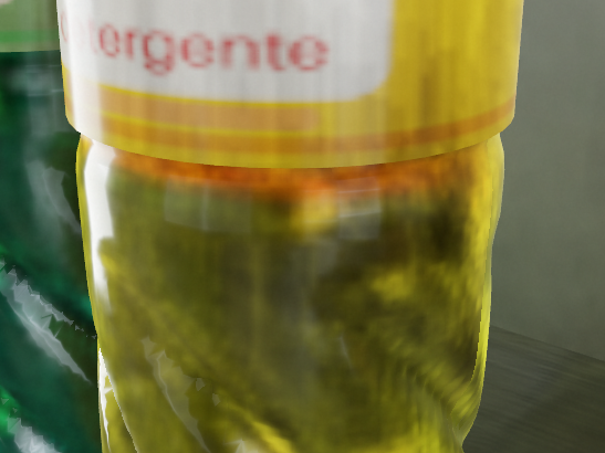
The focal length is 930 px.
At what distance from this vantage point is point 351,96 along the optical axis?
10.0 centimetres

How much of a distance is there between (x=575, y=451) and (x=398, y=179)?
0.671 feet

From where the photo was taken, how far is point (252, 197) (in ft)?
0.345

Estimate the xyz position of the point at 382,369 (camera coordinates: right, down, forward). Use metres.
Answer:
(0.010, 0.018, 0.116)

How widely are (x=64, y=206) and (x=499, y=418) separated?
7.19 inches

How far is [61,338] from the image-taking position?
177mm

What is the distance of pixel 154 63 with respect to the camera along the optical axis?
10.1 cm

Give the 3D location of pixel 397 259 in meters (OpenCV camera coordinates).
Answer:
(0.011, 0.004, 0.110)

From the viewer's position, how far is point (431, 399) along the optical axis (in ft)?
0.414

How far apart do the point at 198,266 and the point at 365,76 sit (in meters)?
0.030

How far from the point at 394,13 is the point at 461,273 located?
0.119 ft

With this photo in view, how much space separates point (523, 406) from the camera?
30.8 cm

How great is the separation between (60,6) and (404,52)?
44 millimetres

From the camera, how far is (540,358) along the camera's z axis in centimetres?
33.7

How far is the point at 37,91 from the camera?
15.7 cm

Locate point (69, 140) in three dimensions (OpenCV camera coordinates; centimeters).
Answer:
(-4.1, -1.5, 16.2)

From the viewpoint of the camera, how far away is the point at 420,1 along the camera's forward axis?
0.099 meters

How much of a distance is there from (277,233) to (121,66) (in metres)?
0.026
